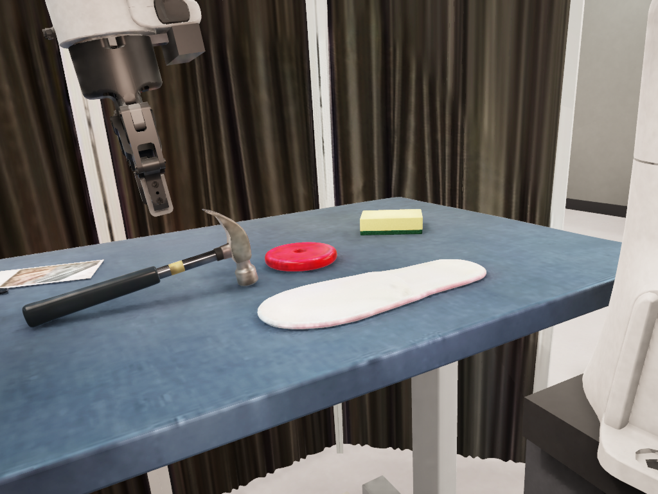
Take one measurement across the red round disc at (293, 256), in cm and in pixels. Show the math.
Real size: about 9.4 cm
Opposite edges: (264, 256), (336, 256)
Apparent size = 336 - 264 = 72 px
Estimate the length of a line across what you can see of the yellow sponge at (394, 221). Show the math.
Real size: about 9.7 cm
Opposite edges: (359, 222), (422, 221)
Apparent size = sqrt((422 - 359)^2 + (222 - 221)^2) = 63 px
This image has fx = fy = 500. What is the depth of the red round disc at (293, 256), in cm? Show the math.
Distance = focal length * real size / apparent size = 500 * 9.4 / 72 = 65.3 cm
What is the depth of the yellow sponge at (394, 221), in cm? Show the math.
Distance = focal length * real size / apparent size = 500 * 9.7 / 63 = 77.0 cm
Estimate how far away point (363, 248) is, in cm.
70.9
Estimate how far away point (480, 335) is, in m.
0.451
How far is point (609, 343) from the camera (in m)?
0.265
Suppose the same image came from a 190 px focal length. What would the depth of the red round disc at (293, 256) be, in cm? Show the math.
Distance = focal length * real size / apparent size = 190 * 9.4 / 72 = 24.8 cm
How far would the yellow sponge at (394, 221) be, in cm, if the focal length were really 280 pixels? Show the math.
Distance = focal length * real size / apparent size = 280 * 9.7 / 63 = 43.1 cm
